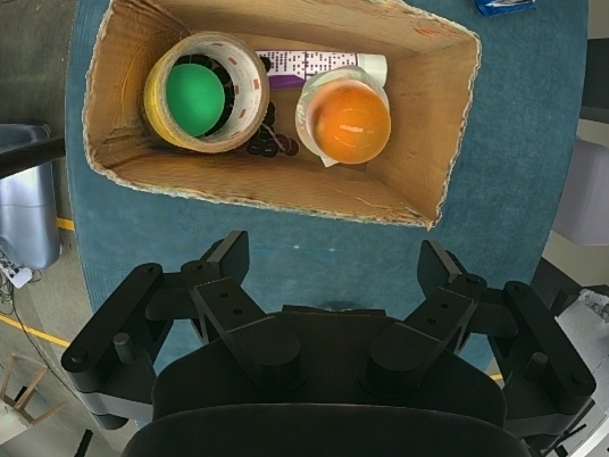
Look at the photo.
Work out how far the jelly cup at x=357, y=107 is from the tape roll at x=245, y=60.
Answer:
about 93 millimetres
Point x=128, y=160 or point x=17, y=102, which one's closer?
Answer:
point x=128, y=160
Determine the distance from point x=17, y=102 to point x=220, y=36.
Answer:
about 1474 millimetres
What's the straight distance from point x=158, y=273 over to point x=43, y=15?
Answer:
about 1533 millimetres
Please determine how far apart point x=257, y=104 and point x=419, y=91 are.
Answer:
about 131 millimetres
